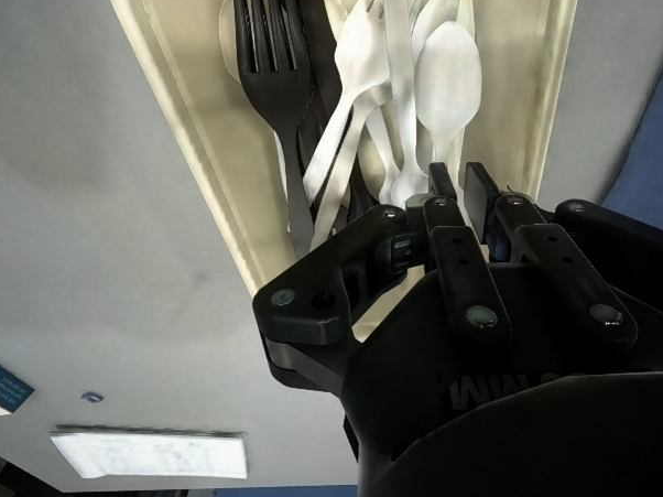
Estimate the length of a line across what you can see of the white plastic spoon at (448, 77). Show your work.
True size ≈ 5.9 cm
Opposite edges: (448, 21), (448, 149)
Size in pixels = 149 - 21 = 128 px
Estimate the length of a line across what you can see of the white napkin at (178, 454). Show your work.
True size ≈ 22.1 cm
Opposite edges: (59, 450), (248, 457)
Size in pixels = √((248 - 59)² + (457 - 450)²) = 189 px
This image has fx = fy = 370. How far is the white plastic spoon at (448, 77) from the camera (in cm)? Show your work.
Depth = focal length · true size / size in pixels = 370 · 5.9 / 128 = 17.1 cm
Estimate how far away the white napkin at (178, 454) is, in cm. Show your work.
Depth = focal length · true size / size in pixels = 370 · 22.1 / 189 = 43.3 cm
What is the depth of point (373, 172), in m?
0.217
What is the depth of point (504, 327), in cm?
7.2
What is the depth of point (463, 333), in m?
0.072
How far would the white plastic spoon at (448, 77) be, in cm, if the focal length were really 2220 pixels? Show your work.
Depth = focal length · true size / size in pixels = 2220 · 5.9 / 128 = 102.3 cm
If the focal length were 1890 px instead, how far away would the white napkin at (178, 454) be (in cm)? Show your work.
Depth = focal length · true size / size in pixels = 1890 · 22.1 / 189 = 221.0 cm
